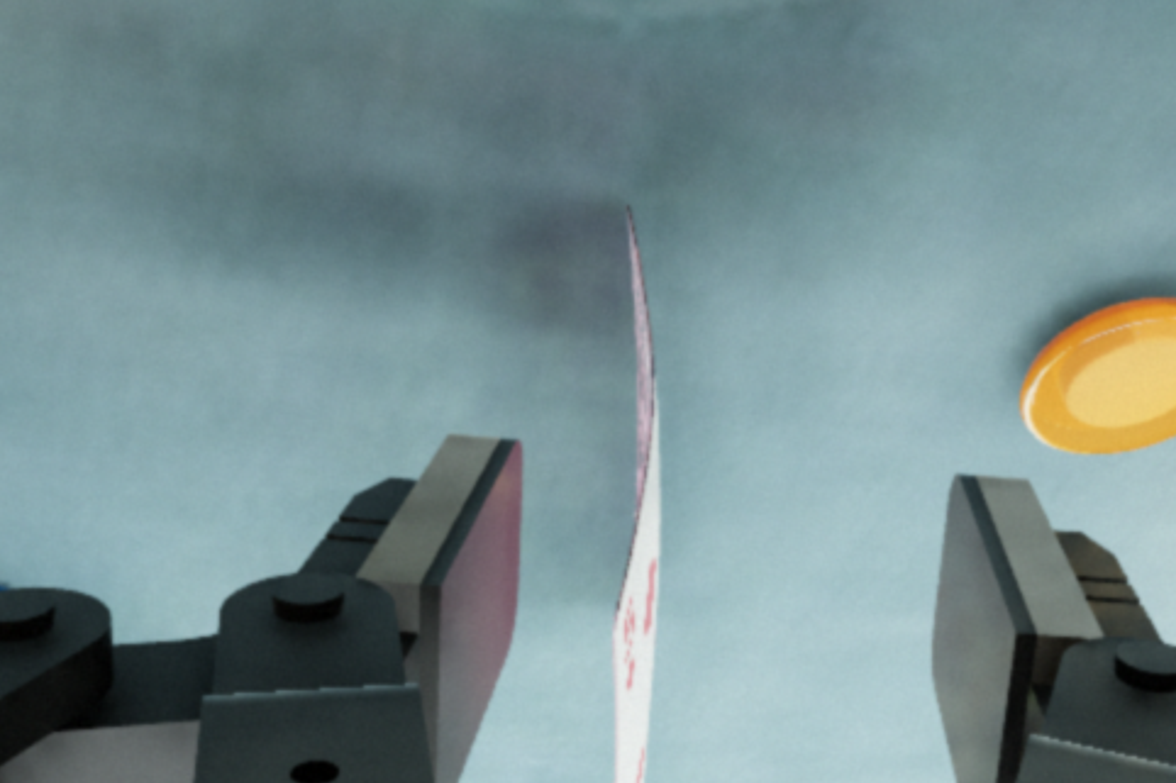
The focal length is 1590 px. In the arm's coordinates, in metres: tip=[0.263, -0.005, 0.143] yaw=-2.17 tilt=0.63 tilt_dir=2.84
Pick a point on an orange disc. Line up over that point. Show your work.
Orange disc: at (1162, 384)
Going straight down, the gripper lands at: (667, 218)
Gap right in the picture ≈ 0.064 m
Gap up in the picture ≈ -0.029 m
Picture right, in the arm's axes = (cos(yaw), sin(yaw)) = (cos(-2.17), sin(-2.17)) = (-0.564, -0.826)
Picture up, in the arm's axes = (-sin(yaw), cos(yaw)) = (0.826, -0.564)
Move = gap right * picture right + gap up * picture up = 0.064 * (-0.564, -0.826) + (-0.029) * (0.826, -0.564) = (-0.060, -0.037) m
New position = tip + move = (0.263, -0.005) + (-0.060, -0.037) = (0.203, -0.042) m
Distance to move = sqrt((-0.060)^2 + (-0.037)^2) = 0.070 m
Already lined up (within 0.02 m)? 0.070 >= 0.02, so no
